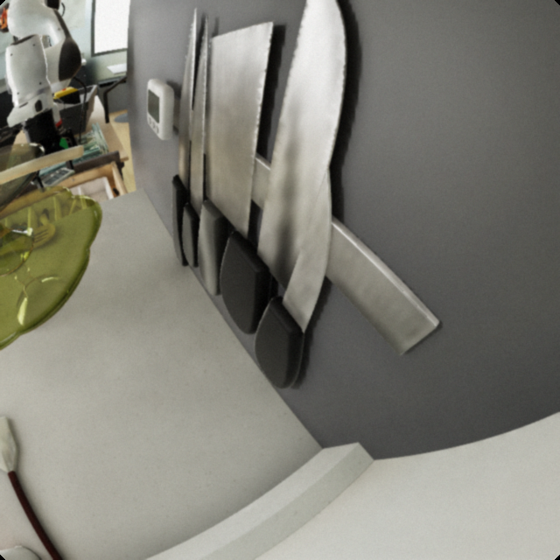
whether the magnetic strip near x=364, y=280 is farther from the viewer than the spot at x=136, y=140
a. Yes
b. No

b

Identify the one closer to the camera: the spot at x=448, y=299 or the knife near x=233, y=137.
a. the spot at x=448, y=299
b. the knife near x=233, y=137

a

What's the z-distance of the spot at x=493, y=216 from the camera?
a. 23.8 cm
b. 40.9 cm
c. 8.0 cm
d. 13.8 cm

c

